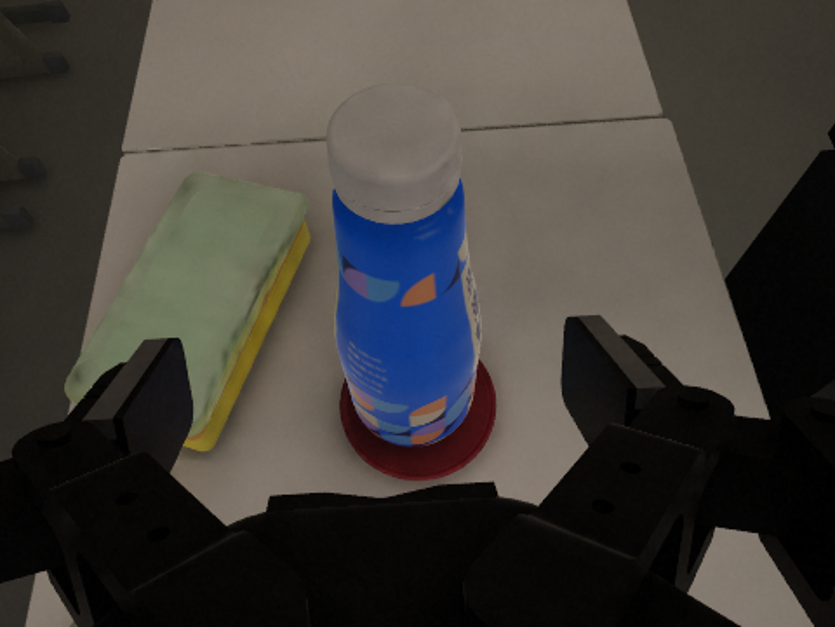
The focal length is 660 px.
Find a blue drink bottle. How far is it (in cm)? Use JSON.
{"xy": [423, 330], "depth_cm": 24.9}
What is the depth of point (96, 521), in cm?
7.5
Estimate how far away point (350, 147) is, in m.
0.189
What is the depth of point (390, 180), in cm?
18.3
